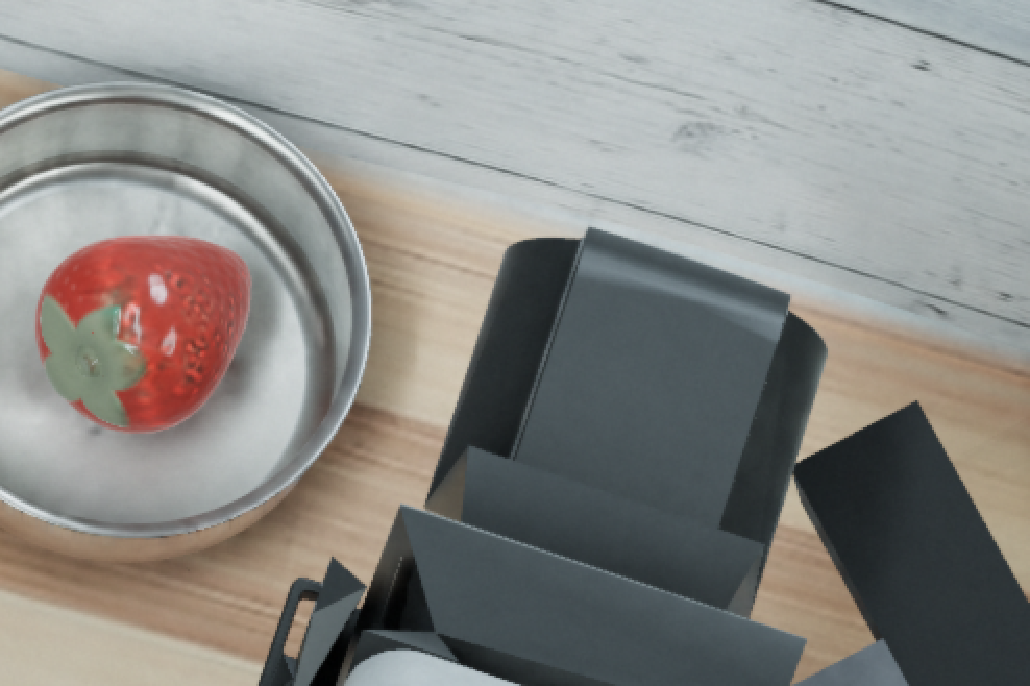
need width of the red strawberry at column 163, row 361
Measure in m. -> 0.04
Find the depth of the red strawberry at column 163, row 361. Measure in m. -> 1.27
